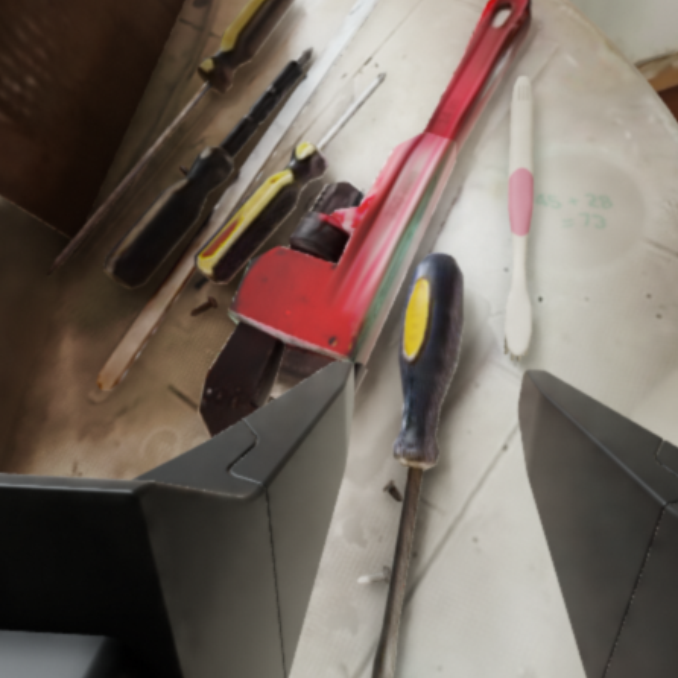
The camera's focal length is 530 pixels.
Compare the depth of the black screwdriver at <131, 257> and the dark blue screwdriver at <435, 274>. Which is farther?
The black screwdriver.
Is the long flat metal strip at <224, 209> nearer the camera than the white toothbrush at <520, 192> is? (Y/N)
N.
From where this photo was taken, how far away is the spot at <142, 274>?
27.6cm.
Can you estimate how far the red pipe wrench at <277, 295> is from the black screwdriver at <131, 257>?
8.1cm.
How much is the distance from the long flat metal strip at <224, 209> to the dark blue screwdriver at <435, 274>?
13.2cm.
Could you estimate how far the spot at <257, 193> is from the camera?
27.3cm.
